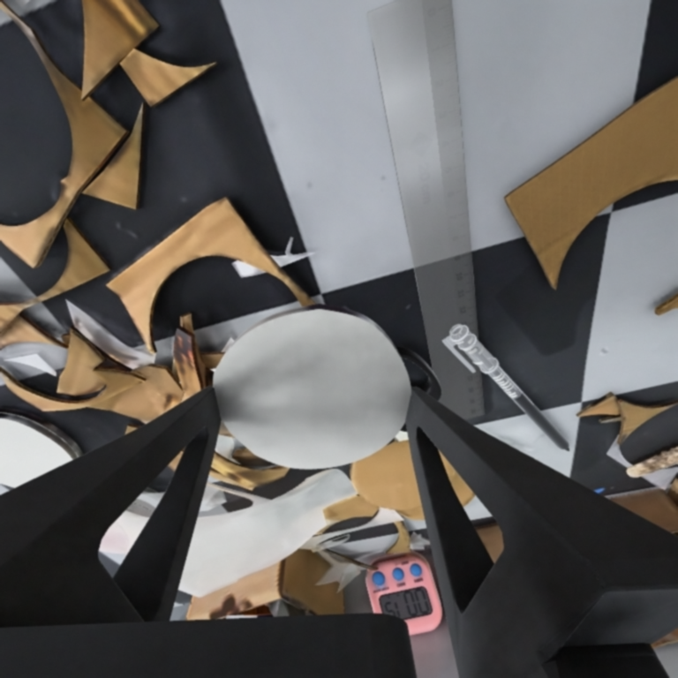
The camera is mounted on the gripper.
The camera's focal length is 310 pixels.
How far from the camera would you say the narrow tan strip located at (659, 461) is (millimeters)? Leave out the unit. 236
Please tell me the depth of the pink kitchen timer located at (409, 580) as seen from the camera. (in millimeters) Leave out the unit. 297
Need to know the nearer one: the white disc located at (324, 379) or the brown cardboard scrap located at (576, 199). white disc
